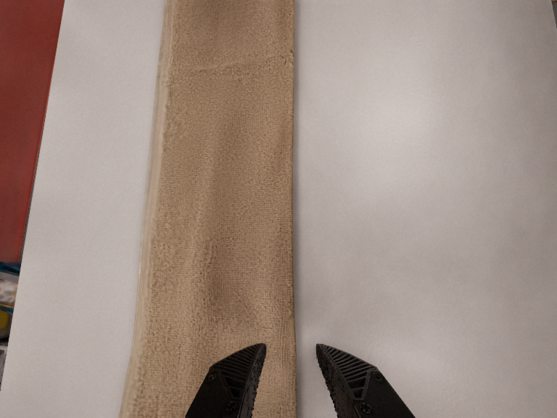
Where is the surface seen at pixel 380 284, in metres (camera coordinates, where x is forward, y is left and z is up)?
(0.177, -0.093, -0.068)

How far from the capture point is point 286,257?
0.183m

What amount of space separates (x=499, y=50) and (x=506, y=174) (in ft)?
0.400

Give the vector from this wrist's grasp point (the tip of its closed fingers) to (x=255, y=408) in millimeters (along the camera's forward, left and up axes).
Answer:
(7, 31, -59)

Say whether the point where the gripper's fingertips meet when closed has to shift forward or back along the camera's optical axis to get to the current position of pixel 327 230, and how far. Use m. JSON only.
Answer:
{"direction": "forward", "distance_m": 0.024}

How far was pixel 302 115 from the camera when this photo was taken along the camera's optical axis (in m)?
0.209

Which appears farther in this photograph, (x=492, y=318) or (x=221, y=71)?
(x=221, y=71)

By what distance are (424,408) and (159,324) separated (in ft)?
0.808

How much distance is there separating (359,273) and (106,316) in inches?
10.78

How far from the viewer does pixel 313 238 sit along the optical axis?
0.191m

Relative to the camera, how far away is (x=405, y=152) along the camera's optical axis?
18.8 centimetres

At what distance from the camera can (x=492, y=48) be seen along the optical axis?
0.187 meters

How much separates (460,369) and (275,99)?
0.295 meters

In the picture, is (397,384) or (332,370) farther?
(397,384)

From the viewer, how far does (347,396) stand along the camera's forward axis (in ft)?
0.343

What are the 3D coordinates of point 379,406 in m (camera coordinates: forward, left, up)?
(0.094, -0.049, -0.096)

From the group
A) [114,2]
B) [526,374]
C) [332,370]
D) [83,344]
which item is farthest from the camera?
[114,2]

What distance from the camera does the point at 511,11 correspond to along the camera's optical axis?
7.41 inches

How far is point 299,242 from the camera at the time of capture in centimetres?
19.3

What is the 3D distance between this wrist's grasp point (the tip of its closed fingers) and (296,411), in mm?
58

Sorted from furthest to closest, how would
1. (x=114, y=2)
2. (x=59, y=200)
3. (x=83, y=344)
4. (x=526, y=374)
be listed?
1. (x=114, y=2)
2. (x=59, y=200)
3. (x=83, y=344)
4. (x=526, y=374)

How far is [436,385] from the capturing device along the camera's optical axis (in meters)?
0.161

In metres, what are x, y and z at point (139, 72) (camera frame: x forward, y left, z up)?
(0.251, 0.179, 0.176)

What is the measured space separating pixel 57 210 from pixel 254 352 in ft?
0.974

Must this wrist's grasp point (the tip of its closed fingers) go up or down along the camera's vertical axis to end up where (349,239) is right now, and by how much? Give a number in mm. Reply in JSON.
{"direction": "up", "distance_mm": 89}

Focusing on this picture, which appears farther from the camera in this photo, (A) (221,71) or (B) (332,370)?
(A) (221,71)

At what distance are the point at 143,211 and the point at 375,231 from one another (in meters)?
0.247
